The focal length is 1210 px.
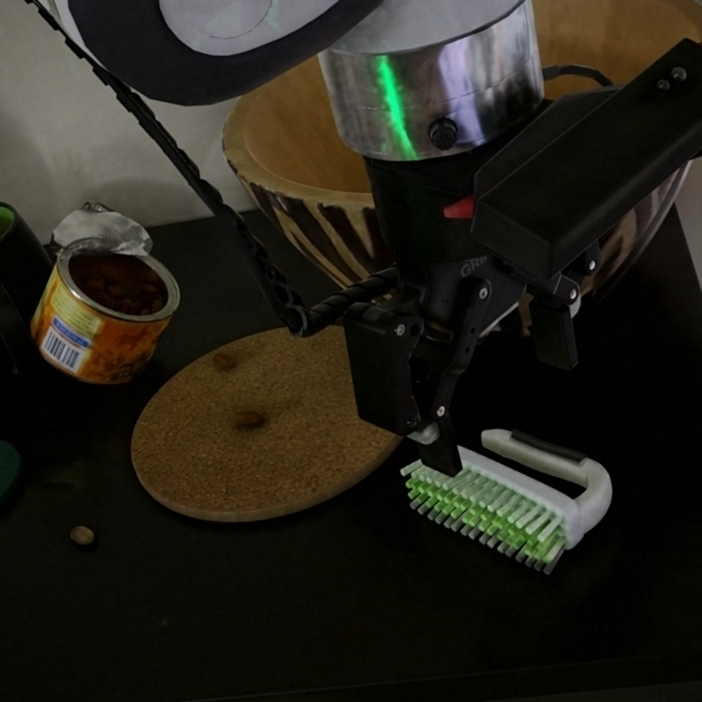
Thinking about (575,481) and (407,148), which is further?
(575,481)

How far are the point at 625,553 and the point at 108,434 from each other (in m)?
0.353

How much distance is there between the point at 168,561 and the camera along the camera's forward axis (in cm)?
68.0

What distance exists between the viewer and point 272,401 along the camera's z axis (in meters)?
0.765

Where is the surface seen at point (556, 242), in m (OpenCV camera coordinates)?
(0.072, -0.038, 0.420)

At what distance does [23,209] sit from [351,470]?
0.476 meters

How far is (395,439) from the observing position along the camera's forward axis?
710mm

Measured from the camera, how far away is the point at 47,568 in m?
0.698

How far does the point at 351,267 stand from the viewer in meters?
0.700

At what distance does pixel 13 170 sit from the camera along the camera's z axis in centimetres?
100.7

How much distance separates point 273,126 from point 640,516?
36.0cm

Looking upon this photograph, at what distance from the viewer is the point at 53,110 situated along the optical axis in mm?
971

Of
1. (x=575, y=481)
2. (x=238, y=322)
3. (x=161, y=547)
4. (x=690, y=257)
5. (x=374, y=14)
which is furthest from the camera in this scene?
(x=238, y=322)

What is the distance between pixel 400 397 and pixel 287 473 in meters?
0.196

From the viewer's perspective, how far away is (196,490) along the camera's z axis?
2.333 ft

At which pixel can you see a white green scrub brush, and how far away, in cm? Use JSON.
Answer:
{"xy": [557, 518], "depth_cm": 59.8}

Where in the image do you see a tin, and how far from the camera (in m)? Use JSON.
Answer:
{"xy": [71, 326], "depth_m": 0.781}

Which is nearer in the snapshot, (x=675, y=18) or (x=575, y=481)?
(x=575, y=481)

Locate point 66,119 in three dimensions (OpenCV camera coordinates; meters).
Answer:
(-0.230, -0.187, 0.974)
